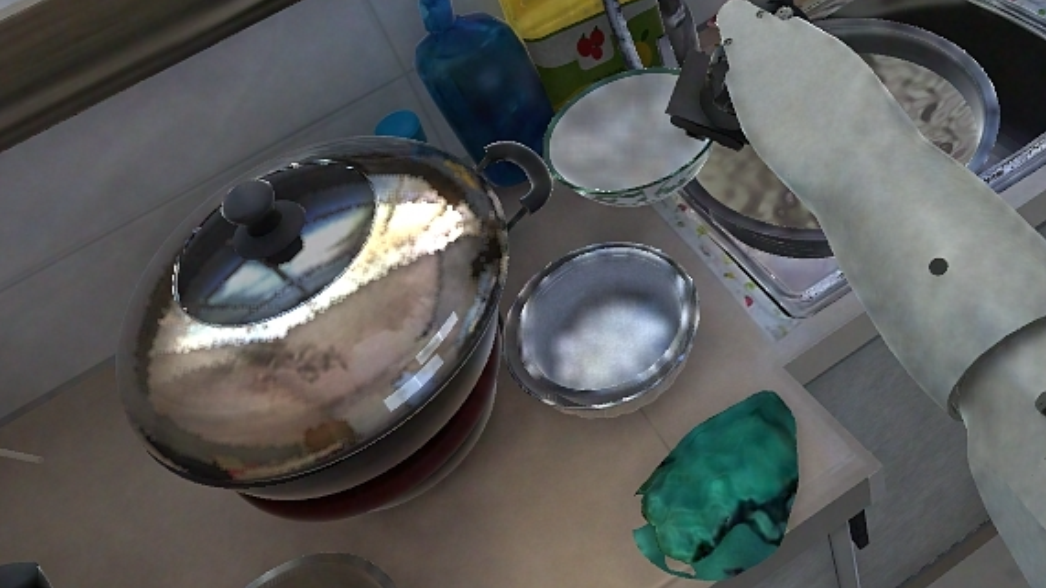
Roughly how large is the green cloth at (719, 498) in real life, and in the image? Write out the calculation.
Real span ≈ 15.0 cm
Opposite edges: (637, 543), (798, 456)
Span in the image = √((798 − 637)² + (543 − 456)²) = 183 px
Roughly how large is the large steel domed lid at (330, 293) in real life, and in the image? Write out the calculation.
Real span ≈ 32.9 cm
Opposite edges: (130, 427), (490, 187)
Span in the image = √((490 − 130)² + (427 − 187)²) = 433 px
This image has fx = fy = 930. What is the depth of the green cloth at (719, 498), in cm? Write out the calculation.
Depth = focal length × real span / span in the image = 930 × 15.0 / 183 = 76.2 cm
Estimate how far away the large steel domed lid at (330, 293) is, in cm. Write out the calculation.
Depth = focal length × real span / span in the image = 930 × 32.9 / 433 = 70.7 cm
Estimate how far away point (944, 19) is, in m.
1.19
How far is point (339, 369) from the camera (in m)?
0.67
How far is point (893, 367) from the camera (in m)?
0.97
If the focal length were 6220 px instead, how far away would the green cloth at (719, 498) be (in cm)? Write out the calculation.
Depth = focal length × real span / span in the image = 6220 × 15.0 / 183 = 509.8 cm
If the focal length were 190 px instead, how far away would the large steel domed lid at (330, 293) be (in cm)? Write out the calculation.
Depth = focal length × real span / span in the image = 190 × 32.9 / 433 = 14.4 cm
